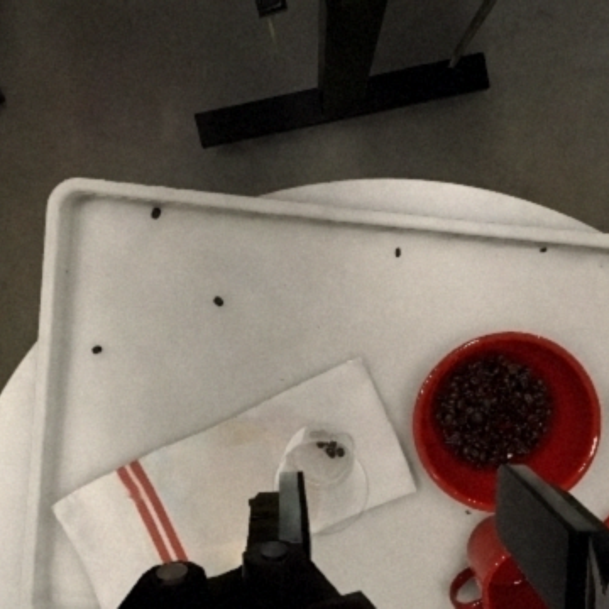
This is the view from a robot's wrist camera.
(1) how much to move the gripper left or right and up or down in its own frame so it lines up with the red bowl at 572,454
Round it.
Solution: It's 23 cm to the right and 12 cm down in the gripper's frame.
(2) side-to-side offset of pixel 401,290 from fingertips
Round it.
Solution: Roughly 9 cm to the right.
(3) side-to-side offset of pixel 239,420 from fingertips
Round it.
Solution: Roughly 7 cm to the left.
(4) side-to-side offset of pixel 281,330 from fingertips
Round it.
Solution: Roughly 3 cm to the left.
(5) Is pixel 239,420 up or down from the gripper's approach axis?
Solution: For pointing at pixel 239,420, the required vertical shift in the gripper's frame is down.
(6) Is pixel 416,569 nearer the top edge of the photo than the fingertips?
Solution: No.
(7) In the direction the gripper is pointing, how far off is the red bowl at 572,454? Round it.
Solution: I'd say 34 cm.
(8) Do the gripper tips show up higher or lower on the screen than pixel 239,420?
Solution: In the shot, the gripper tips appear lower than pixel 239,420.
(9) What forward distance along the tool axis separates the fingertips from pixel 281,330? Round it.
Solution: 41 cm more.
